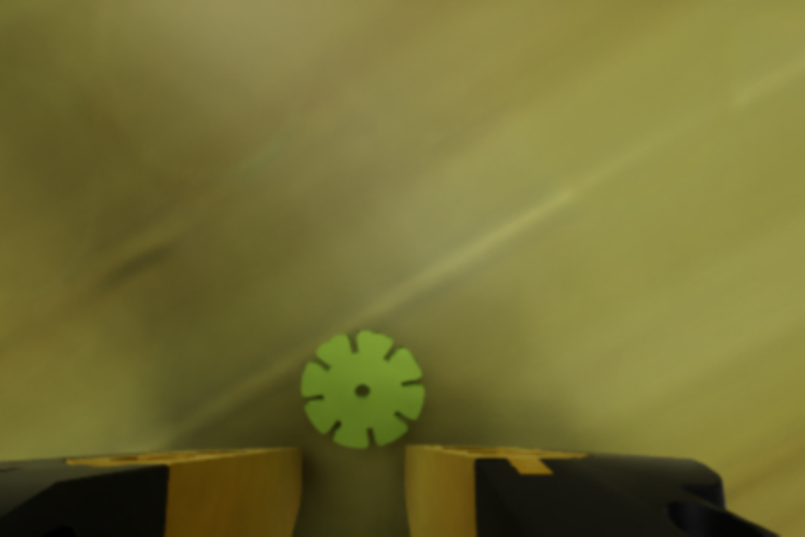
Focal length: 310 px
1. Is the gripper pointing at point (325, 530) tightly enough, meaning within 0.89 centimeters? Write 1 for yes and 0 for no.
0
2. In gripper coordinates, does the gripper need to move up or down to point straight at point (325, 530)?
down
